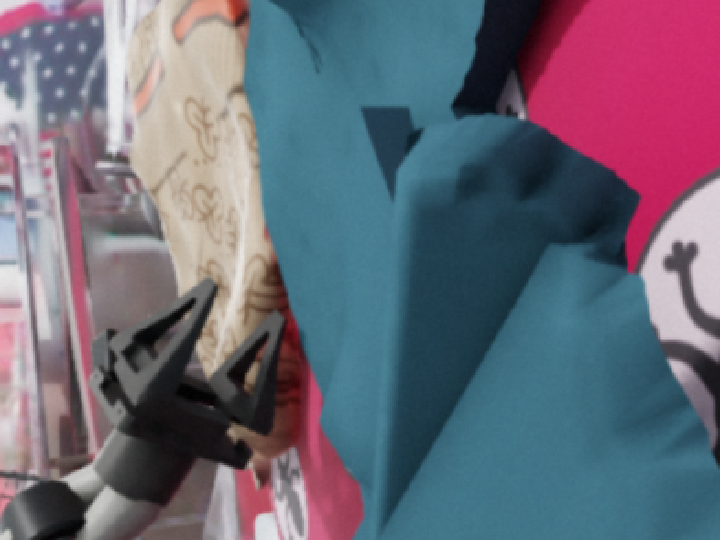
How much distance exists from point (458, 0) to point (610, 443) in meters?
0.22

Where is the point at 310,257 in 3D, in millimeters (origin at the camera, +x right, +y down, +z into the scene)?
(-30, -7, 572)

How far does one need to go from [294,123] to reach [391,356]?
0.991 feet

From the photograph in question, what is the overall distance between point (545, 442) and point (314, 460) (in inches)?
18.68

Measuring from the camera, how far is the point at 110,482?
1.922ft

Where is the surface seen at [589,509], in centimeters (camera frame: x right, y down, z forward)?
(5.6, 5.8, 21.8)

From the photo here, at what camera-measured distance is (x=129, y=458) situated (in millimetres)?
584

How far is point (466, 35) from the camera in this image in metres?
0.36

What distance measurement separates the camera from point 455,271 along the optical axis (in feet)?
0.81

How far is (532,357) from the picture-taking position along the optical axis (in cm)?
24.0

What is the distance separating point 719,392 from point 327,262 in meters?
0.30

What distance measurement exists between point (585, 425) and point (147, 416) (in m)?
0.42

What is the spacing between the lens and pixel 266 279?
670 millimetres

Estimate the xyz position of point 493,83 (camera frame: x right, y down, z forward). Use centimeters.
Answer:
(5.4, -7.4, 37.5)

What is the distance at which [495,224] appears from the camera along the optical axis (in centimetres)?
23.1

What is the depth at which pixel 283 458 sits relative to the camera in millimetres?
787

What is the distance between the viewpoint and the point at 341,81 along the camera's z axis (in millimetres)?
504

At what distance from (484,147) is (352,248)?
161mm
